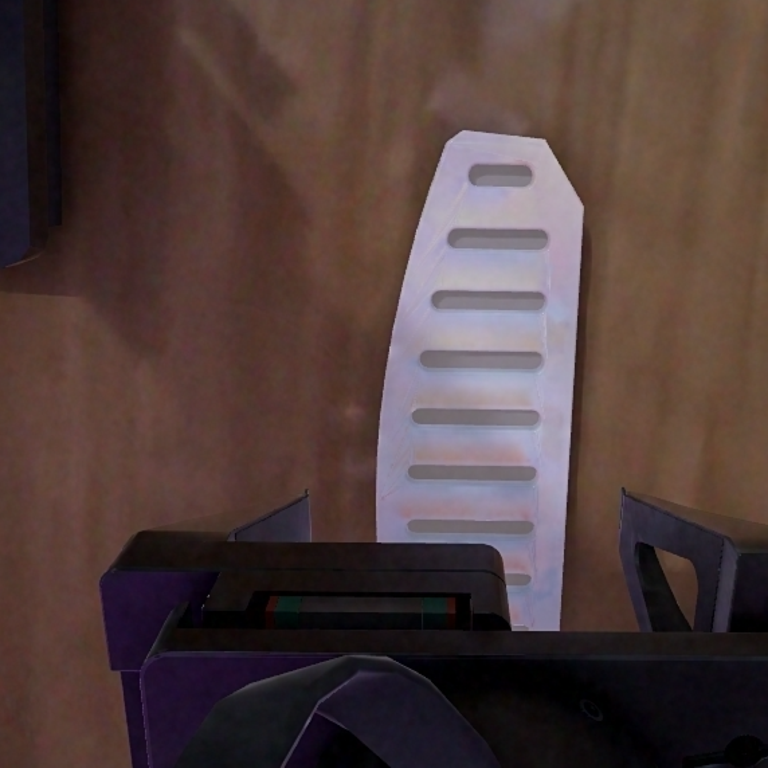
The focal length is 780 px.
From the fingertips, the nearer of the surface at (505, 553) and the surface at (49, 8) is the surface at (505, 553).
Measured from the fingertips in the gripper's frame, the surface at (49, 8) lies 11.6 cm to the left, 13.5 cm up and 4.0 cm forward.
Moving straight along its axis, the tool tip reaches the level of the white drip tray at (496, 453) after 1.4 cm.
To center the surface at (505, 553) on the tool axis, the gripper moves 1.3 cm to the right and 2.0 cm down.
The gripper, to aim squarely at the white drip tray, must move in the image up.
